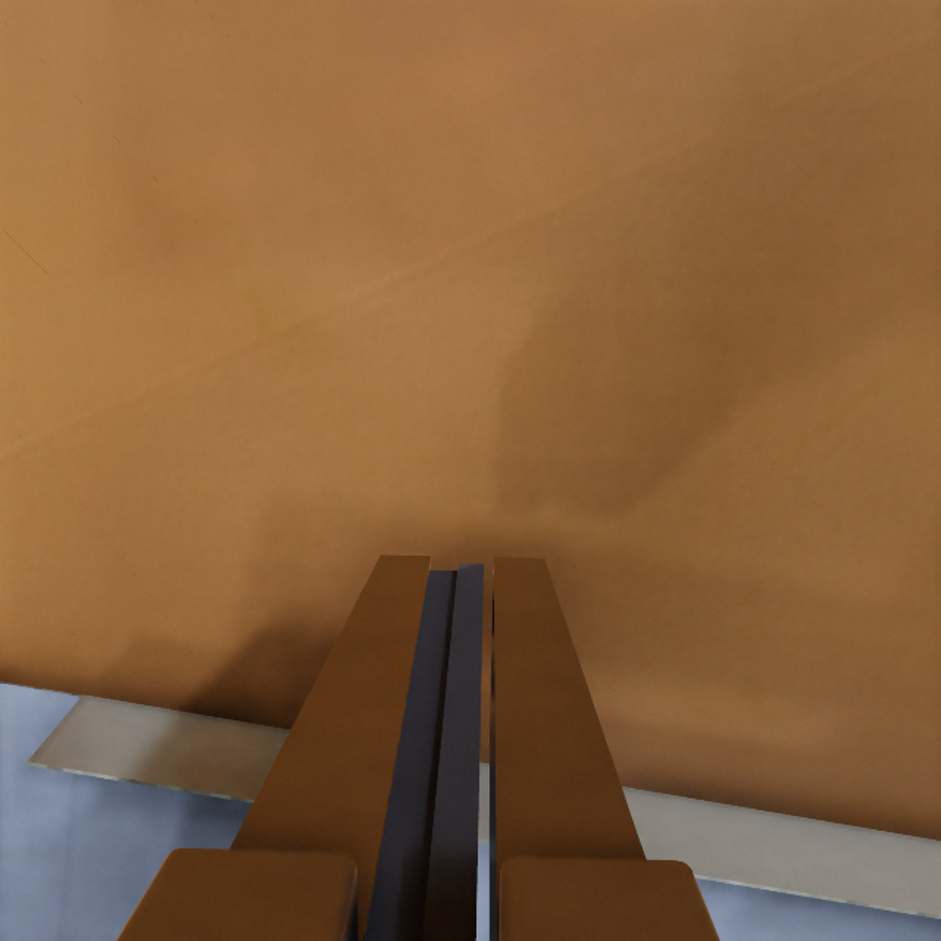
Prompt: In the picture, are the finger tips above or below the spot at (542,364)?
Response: In the picture, the finger tips are below the spot at (542,364).

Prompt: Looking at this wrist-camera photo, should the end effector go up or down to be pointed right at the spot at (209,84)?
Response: I'd say up.

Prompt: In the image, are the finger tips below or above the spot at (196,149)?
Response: The finger tips appear below the spot at (196,149) in the image.

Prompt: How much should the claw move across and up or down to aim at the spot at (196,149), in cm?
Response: Adjust 2.7cm left and 4.1cm up.

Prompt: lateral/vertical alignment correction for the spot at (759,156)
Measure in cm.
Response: Move 2.9cm right and 4.0cm up.

